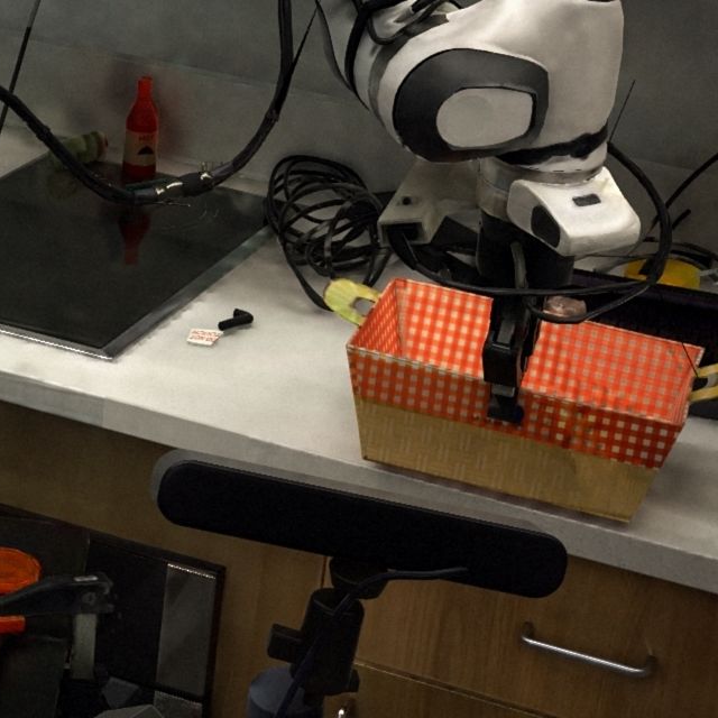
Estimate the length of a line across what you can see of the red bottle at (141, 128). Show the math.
Real size ≈ 10.6 cm
Edge pixels: (138, 178), (145, 78)
Size in the image = √((145 − 138)² + (178 − 78)²) = 100 px
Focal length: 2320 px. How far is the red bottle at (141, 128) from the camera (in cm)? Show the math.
Depth = focal length × real size ÷ size in the image = 2320 × 10.6 ÷ 100 = 245.9 cm
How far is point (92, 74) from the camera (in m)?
2.557
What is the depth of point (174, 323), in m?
2.124
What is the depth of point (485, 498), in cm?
184.1
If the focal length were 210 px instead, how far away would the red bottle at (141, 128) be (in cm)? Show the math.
Depth = focal length × real size ÷ size in the image = 210 × 10.6 ÷ 100 = 22.3 cm
